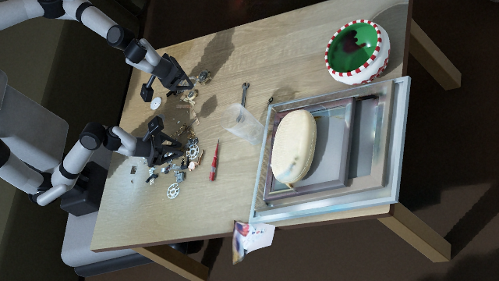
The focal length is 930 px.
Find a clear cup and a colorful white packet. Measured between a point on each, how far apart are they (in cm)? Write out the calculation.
Clear cup: pixel (251, 131), depth ~ 247.6 cm
Colorful white packet: pixel (251, 237), depth ~ 238.5 cm
Gap across the image ~ 27.4 cm
Depth gap = 247.6 - 238.5 = 9.1 cm
Total distance = sqrt(gap across the image**2 + depth gap**2) = sqrt(27.4**2 + 9.1**2) = 28.9 cm
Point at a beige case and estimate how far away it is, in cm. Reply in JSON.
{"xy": [295, 154], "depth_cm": 230.7}
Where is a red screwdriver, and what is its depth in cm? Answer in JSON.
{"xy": [213, 168], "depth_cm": 257.2}
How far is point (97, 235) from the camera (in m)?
2.77
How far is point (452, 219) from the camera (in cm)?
255.7
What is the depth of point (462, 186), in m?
2.58
